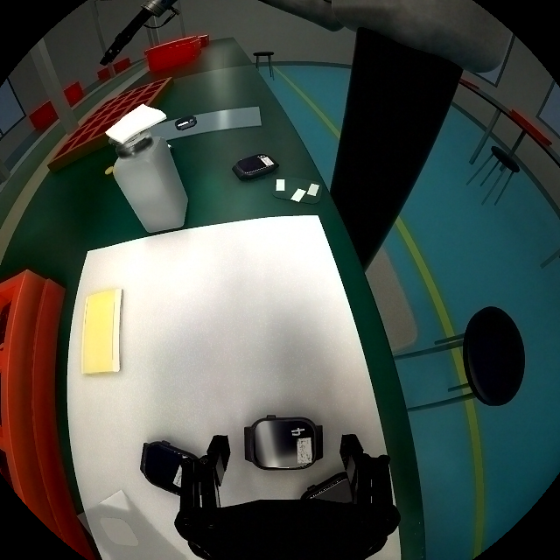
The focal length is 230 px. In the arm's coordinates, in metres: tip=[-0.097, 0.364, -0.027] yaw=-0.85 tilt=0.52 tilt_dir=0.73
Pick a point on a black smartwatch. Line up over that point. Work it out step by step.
Black smartwatch: at (299, 439)
Spot straight below the gripper: (284, 439)
Error right in the picture: about 0.010 m
Error up in the picture: about -0.001 m
Picture right, in the arm's axes = (cos(yaw), sin(yaw)) = (cos(-0.85), sin(-0.85)) = (0.660, -0.751)
Picture up, in the arm's axes = (-sin(yaw), cos(yaw)) = (0.751, 0.660)
Move = error right * picture right + error up * picture up = 0.010 * (0.660, -0.751) + (-0.001) * (0.751, 0.660) = (0.006, -0.008) m
New position = tip + move = (-0.097, 0.364) + (0.006, -0.008) = (-0.091, 0.356) m
Distance to move = sqrt(0.006^2 + (-0.008)^2) = 0.010 m
Lined up to begin with (within 0.02 m)? 0.010 < 0.02, so yes
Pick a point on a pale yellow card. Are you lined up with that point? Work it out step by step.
Pale yellow card: at (98, 339)
Spot straight below the gripper: (284, 439)
Error right in the picture: about -0.178 m
Error up in the picture: about 0.064 m
Picture right, in the arm's axes = (cos(yaw), sin(yaw)) = (cos(-0.85), sin(-0.85)) = (0.660, -0.751)
Picture up, in the arm's axes = (-sin(yaw), cos(yaw)) = (0.751, 0.660)
Move = error right * picture right + error up * picture up = -0.178 * (0.660, -0.751) + 0.064 * (0.751, 0.660) = (-0.069, 0.176) m
New position = tip + move = (-0.097, 0.364) + (-0.069, 0.176) = (-0.166, 0.540) m
Distance to move = sqrt((-0.069)^2 + 0.176^2) = 0.189 m
Lined up (within 0.02 m)? 0.189 >= 0.02, so no
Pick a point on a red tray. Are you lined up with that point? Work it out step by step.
Red tray: at (42, 336)
Spot straight below the gripper: (284, 439)
Error right in the picture: about -0.257 m
Error up in the picture: about 0.050 m
Picture right, in the arm's axes = (cos(yaw), sin(yaw)) = (cos(-0.85), sin(-0.85)) = (0.660, -0.751)
Picture up, in the arm's axes = (-sin(yaw), cos(yaw)) = (0.751, 0.660)
Move = error right * picture right + error up * picture up = -0.257 * (0.660, -0.751) + 0.050 * (0.751, 0.660) = (-0.132, 0.226) m
New position = tip + move = (-0.097, 0.364) + (-0.132, 0.226) = (-0.229, 0.590) m
Distance to move = sqrt((-0.132)^2 + 0.226^2) = 0.262 m
Lined up (within 0.02 m)? 0.262 >= 0.02, so no
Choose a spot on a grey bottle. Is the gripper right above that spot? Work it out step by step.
Grey bottle: at (141, 164)
Spot straight below the gripper: (284, 439)
Error right in the picture: about -0.122 m
Error up in the picture: about 0.195 m
Picture right, in the arm's axes = (cos(yaw), sin(yaw)) = (cos(-0.85), sin(-0.85)) = (0.660, -0.751)
Picture up, in the arm's axes = (-sin(yaw), cos(yaw)) = (0.751, 0.660)
Move = error right * picture right + error up * picture up = -0.122 * (0.660, -0.751) + 0.195 * (0.751, 0.660) = (0.066, 0.220) m
New position = tip + move = (-0.097, 0.364) + (0.066, 0.220) = (-0.031, 0.584) m
Distance to move = sqrt(0.066^2 + 0.220^2) = 0.230 m
Lined up (within 0.02 m)? 0.230 >= 0.02, so no
